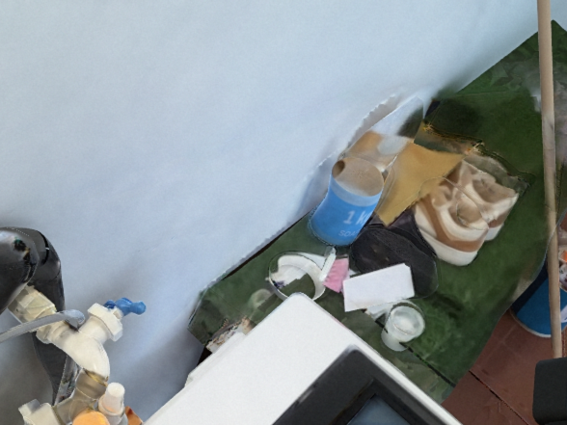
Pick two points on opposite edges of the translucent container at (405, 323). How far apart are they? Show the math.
Physical size ≈ 7.4 cm
Edge pixels: (393, 349), (413, 309)
Size in the image = √((413 - 393)² + (349 - 309)²) = 45 px
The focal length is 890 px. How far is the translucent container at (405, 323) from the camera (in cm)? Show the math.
Distance from the camera = focal length · physical size / size in the image = 890 · 7.4 / 45 = 146.4 cm
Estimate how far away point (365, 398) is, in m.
1.001
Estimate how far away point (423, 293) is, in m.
1.527
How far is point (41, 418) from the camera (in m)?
0.772
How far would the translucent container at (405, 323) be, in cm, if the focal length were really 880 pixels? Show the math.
Distance from the camera = focal length · physical size / size in the image = 880 · 7.4 / 45 = 144.7 cm
